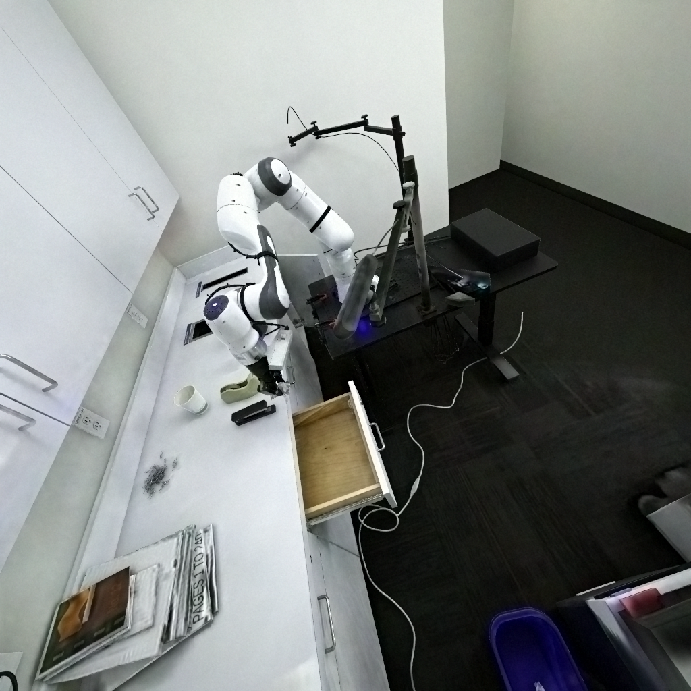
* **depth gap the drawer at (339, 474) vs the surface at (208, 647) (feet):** 1.1
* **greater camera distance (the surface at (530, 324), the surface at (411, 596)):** surface at (530, 324)
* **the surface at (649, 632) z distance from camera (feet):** 1.9
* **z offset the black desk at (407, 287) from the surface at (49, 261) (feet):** 2.1
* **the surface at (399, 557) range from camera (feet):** 4.6
